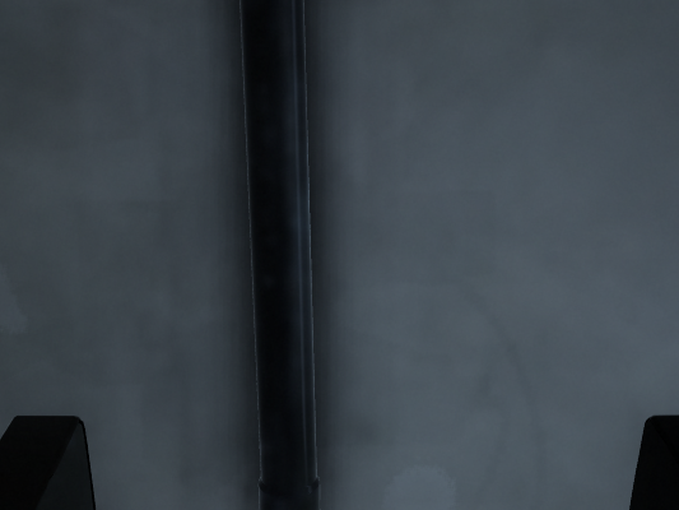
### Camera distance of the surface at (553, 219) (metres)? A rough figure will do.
0.15 m

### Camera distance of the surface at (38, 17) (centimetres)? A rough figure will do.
14 cm

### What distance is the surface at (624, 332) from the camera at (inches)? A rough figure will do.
6 in

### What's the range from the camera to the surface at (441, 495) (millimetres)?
162 mm

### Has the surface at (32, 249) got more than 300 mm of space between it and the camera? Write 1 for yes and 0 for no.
0

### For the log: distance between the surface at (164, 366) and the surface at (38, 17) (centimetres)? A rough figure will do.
6 cm

